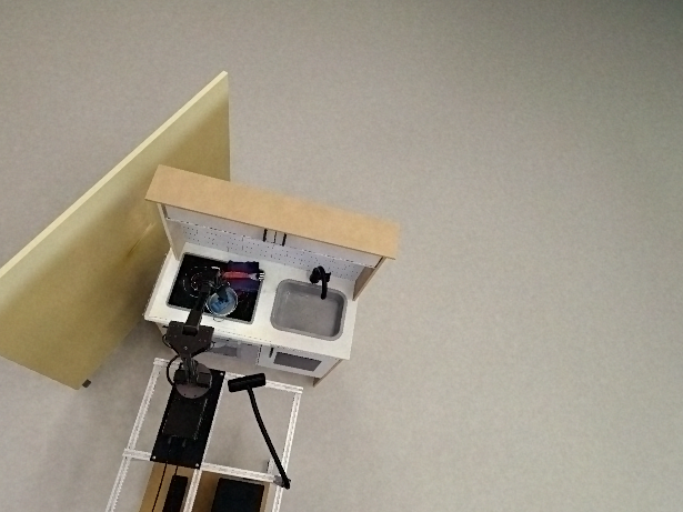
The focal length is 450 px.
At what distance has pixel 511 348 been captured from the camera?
7.808ft

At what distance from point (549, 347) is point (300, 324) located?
153.8 cm

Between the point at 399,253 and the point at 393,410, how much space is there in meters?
0.82

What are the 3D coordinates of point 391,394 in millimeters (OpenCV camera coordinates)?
(236, 657, 2150)

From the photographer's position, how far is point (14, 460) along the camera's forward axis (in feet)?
5.71

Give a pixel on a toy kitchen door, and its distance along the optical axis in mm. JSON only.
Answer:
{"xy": [313, 362], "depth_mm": 1626}

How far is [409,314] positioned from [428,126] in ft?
4.18

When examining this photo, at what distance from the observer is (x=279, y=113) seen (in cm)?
269.3

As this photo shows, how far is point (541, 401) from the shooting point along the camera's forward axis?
2293 millimetres

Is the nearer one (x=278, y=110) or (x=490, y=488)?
(x=490, y=488)

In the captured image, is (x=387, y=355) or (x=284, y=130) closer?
(x=387, y=355)

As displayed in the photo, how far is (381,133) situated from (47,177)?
5.990ft

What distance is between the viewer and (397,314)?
232.3cm

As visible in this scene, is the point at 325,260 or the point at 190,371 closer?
the point at 190,371

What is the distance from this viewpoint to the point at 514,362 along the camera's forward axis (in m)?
2.35

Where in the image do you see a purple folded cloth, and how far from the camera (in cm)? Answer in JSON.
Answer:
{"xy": [238, 285], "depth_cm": 148.4}

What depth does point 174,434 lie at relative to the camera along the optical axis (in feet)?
4.08

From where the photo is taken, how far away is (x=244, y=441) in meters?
1.94

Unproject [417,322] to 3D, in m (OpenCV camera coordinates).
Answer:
(0.386, 0.341, 2.328)
